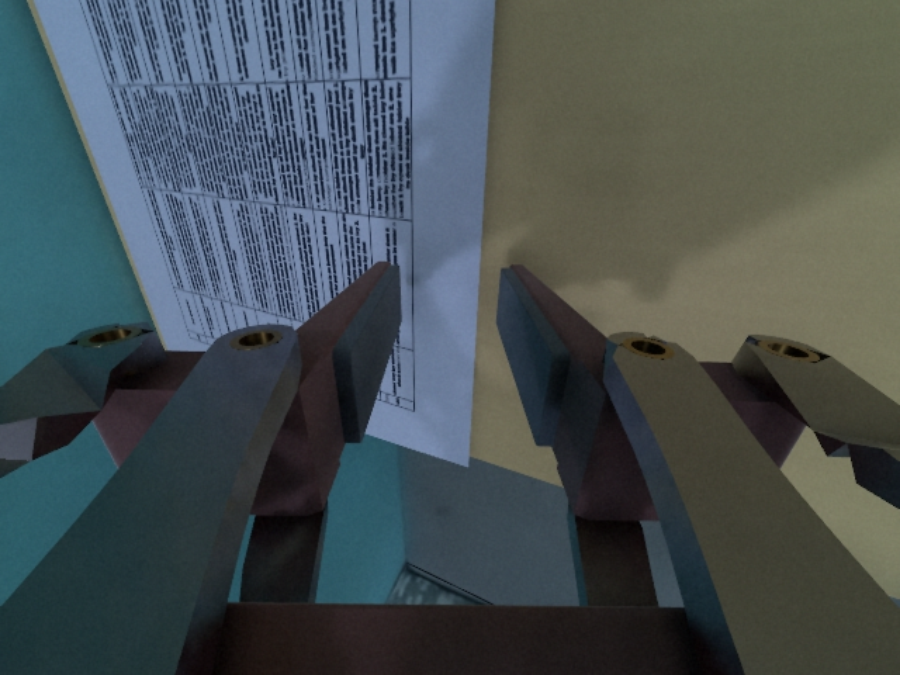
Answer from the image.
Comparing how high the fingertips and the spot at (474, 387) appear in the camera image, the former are higher.
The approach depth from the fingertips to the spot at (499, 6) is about 1.6 cm.
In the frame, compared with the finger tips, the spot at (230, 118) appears higher.
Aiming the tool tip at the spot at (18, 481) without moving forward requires 23.7 cm to the left and 11.6 cm down.
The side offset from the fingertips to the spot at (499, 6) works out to 1.4 cm to the right.
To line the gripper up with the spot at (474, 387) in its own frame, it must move 4.6 cm down.
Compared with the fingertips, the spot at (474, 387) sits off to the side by 1.1 cm to the right.
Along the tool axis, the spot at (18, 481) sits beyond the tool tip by 2.9 cm.
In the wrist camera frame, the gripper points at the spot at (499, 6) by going up.
